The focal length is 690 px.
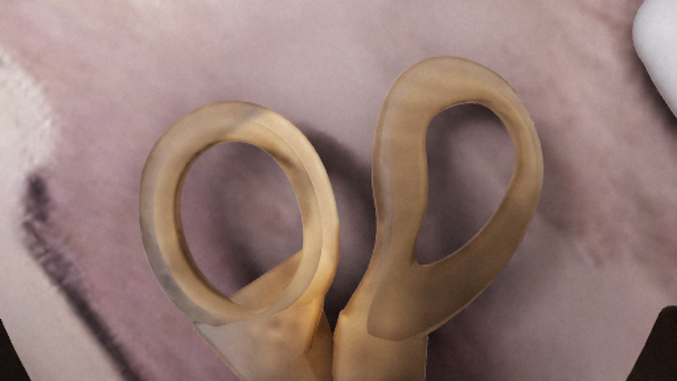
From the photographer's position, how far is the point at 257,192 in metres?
0.183

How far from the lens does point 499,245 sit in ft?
0.492

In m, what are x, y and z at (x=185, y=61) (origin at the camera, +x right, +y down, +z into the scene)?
(-0.040, -0.034, 0.180)

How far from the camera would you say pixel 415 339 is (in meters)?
0.149

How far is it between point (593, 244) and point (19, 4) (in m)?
0.166

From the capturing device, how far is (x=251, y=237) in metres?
0.183

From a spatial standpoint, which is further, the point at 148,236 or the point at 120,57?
the point at 120,57

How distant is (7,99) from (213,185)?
0.056 meters

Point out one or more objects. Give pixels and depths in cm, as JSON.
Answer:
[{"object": "scissors", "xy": [389, 298], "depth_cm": 14.9}]

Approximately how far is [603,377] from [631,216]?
4.6cm

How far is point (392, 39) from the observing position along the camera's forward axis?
0.184 meters

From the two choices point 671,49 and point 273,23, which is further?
point 273,23

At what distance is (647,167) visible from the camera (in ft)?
0.634

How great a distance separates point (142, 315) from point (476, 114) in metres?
0.104

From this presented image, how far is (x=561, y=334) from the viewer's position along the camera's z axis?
0.193 m

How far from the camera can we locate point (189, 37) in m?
0.180

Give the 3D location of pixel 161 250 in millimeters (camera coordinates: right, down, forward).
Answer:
(-37, 13, 146)
